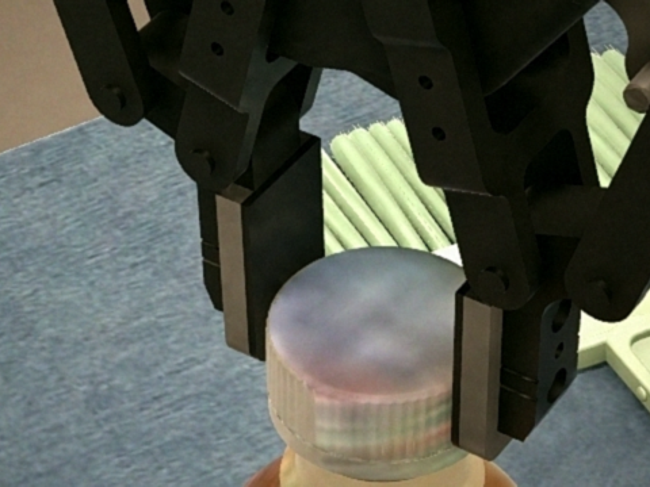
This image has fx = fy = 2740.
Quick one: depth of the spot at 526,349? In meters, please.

0.442 metres

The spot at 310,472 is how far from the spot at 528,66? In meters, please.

0.093 metres

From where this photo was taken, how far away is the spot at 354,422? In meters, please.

0.456 metres

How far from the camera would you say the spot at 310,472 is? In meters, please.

0.483 metres

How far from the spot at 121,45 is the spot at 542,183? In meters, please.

0.072 metres

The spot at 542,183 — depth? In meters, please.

0.438 metres

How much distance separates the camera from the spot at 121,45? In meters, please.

0.448 metres

